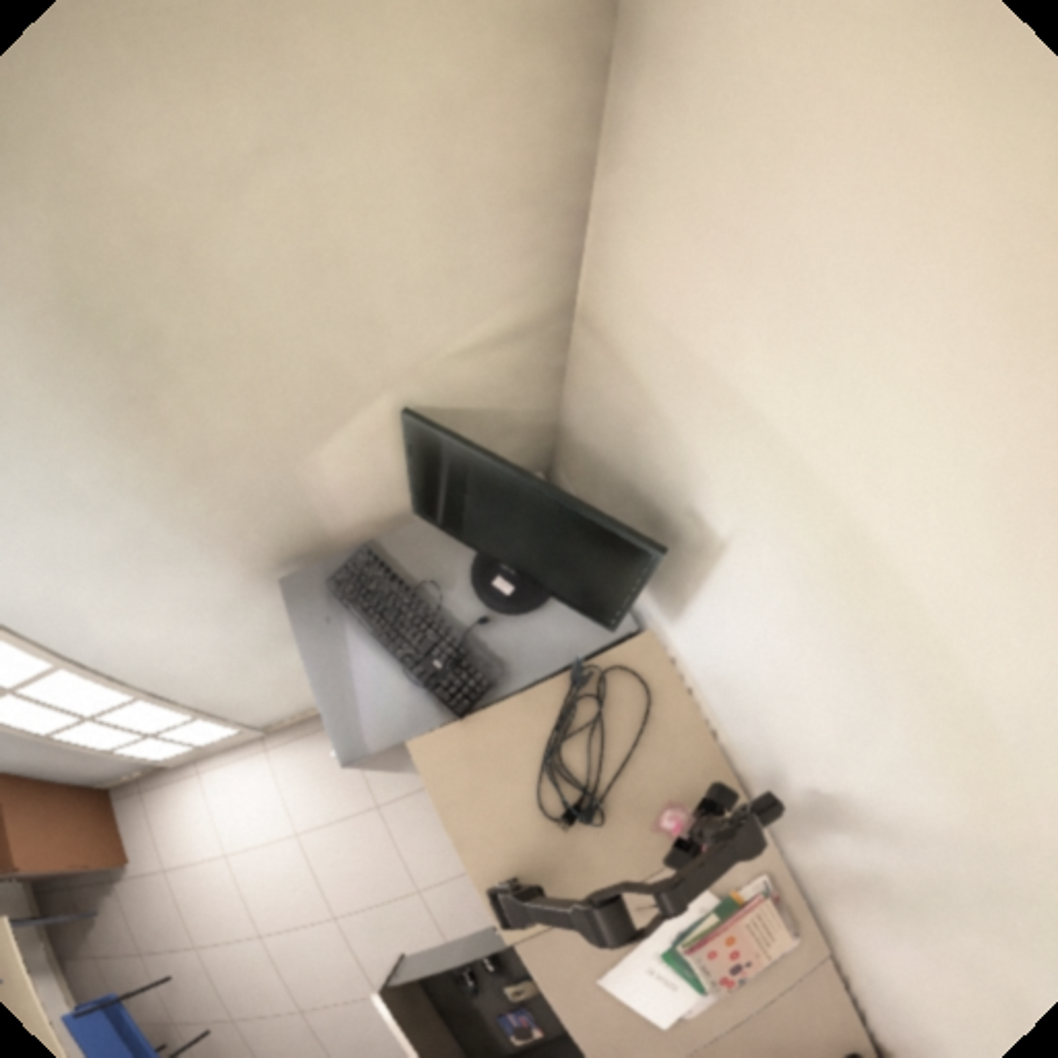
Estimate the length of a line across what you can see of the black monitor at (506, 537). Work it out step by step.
True size ≈ 51.4 cm
Opposite edges: (409, 485), (632, 605)
Size in pixels = √((632 - 409)² + (605 - 485)²) = 253 px
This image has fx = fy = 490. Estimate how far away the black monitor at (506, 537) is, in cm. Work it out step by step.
Distance from the camera = focal length × true size / size in pixels = 490 × 51.4 / 253 = 99.5 cm
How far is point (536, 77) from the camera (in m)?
0.44
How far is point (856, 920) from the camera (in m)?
0.59
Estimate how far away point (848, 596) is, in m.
0.50
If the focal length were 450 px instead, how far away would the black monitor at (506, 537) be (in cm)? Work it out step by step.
Distance from the camera = focal length × true size / size in pixels = 450 × 51.4 / 253 = 91.4 cm
